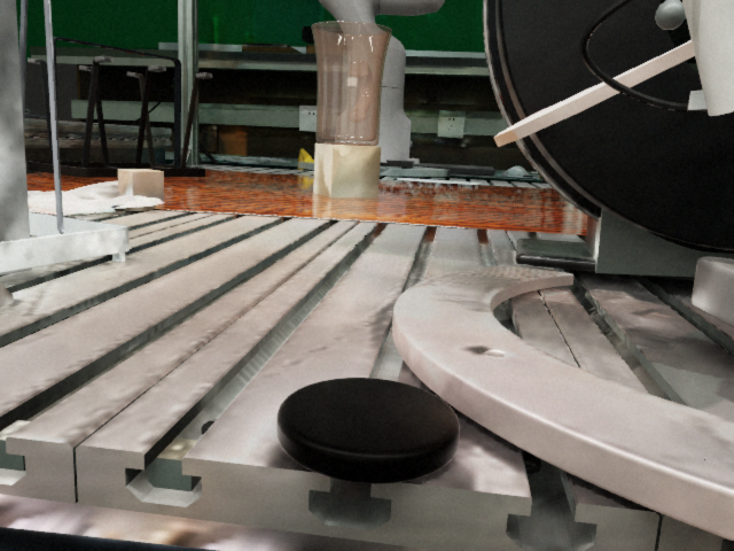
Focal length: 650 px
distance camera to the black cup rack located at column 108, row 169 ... 31.6 inches
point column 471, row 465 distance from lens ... 5.4 inches
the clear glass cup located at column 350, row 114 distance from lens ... 28.0 inches
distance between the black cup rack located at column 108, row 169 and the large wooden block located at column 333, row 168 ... 11.6 inches
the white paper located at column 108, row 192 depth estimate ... 23.1 inches
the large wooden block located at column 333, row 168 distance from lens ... 28.4 inches
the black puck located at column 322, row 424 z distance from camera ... 5.4 inches
